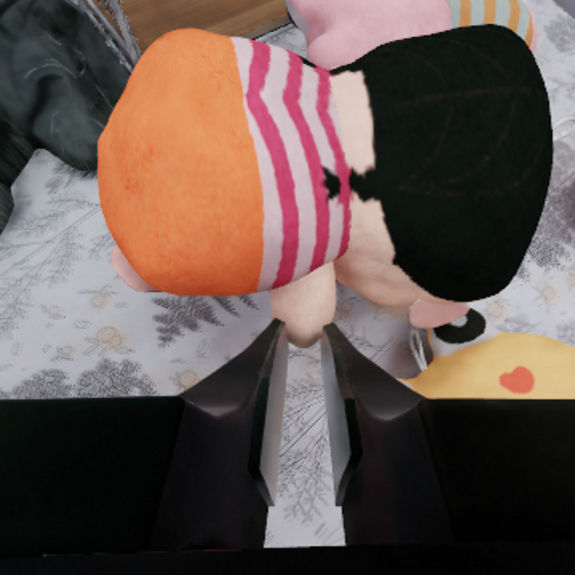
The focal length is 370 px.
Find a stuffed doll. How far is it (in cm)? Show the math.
Location: (422, 170)
Edge pixels: (99, 190), (549, 183)
Size in the image = sqrt((549 - 99)**2 + (190 - 183)**2) = 450 px
Real size ~ 14.8 cm
Distance from the camera = focal length * real size / size in the image = 370 * 14.8 / 450 = 12.2 cm
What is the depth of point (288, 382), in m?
0.238
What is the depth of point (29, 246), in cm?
24.9
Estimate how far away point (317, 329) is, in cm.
13.4
